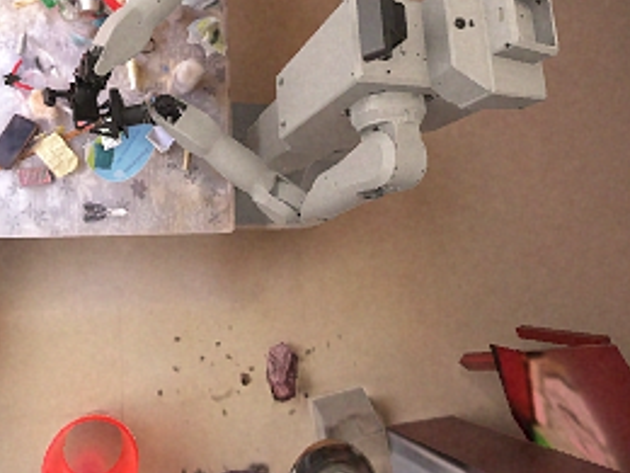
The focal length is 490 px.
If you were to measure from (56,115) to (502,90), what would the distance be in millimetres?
1141

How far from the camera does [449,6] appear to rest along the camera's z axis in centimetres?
94.6

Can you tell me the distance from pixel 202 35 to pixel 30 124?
0.610 metres

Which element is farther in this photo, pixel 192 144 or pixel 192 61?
pixel 192 61

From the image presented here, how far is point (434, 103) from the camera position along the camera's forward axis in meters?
1.115

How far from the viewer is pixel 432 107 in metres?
1.148

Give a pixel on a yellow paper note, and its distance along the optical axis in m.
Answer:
(54, 151), 1.298 m

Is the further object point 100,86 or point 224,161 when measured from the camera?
point 224,161

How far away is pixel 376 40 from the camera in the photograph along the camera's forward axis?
0.844m

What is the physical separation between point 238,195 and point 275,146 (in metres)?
0.452

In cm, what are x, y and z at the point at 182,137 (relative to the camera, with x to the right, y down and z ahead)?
(-35.0, -26.6, 127.1)

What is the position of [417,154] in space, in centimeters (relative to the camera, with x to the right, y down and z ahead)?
(20.8, -17.1, 105.2)

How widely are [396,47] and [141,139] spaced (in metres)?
0.831

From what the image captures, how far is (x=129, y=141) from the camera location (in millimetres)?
1406

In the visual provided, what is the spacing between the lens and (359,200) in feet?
3.817

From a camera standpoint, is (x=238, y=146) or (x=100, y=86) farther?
(x=238, y=146)

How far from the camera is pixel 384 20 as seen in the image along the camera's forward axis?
0.847m

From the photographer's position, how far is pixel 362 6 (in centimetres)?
86.0
